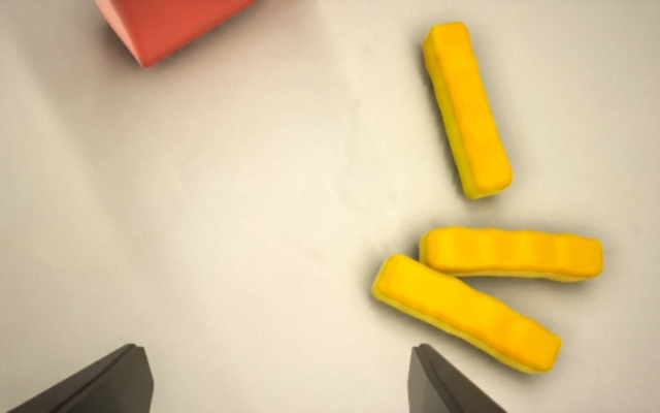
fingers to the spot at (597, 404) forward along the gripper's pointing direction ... 0.046 m.
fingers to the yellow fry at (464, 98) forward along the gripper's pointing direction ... 0.108 m.
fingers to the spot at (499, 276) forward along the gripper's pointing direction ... 0.074 m.
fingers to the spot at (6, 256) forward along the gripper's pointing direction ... 0.066 m.
